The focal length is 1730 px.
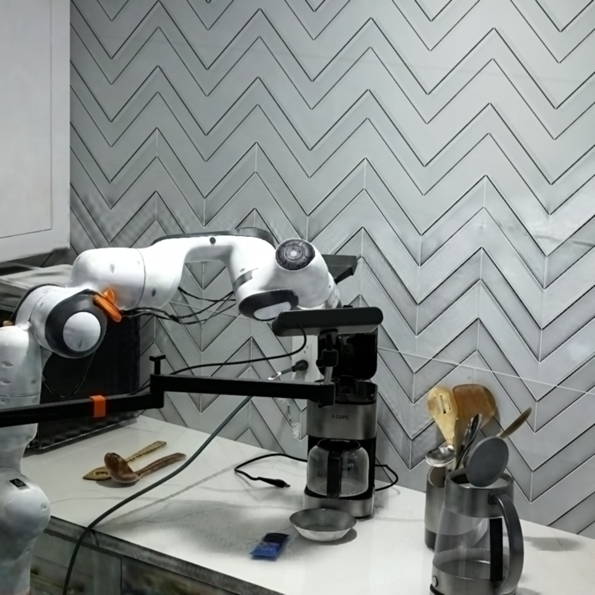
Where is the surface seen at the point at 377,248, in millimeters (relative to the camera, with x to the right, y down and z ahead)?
(169, -104, 3673)

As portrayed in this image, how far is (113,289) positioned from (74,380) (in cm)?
95.1

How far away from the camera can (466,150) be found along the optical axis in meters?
3.496

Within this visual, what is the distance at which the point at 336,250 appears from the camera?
12.274 ft

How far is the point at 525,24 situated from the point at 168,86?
952mm

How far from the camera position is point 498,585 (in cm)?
305.8

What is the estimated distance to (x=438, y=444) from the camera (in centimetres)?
365.5

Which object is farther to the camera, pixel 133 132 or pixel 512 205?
pixel 133 132

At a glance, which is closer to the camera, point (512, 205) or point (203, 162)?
point (512, 205)

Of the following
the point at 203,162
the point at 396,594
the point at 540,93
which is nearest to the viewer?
the point at 396,594

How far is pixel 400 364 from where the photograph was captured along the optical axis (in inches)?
145.03

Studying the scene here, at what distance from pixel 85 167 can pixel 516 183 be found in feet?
3.953

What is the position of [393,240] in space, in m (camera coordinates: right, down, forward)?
(0.201, -0.120, 3.644)

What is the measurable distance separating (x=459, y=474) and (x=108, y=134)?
1417mm

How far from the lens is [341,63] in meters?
3.655

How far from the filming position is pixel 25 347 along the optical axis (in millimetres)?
2951

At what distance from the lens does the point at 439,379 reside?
3.626 meters
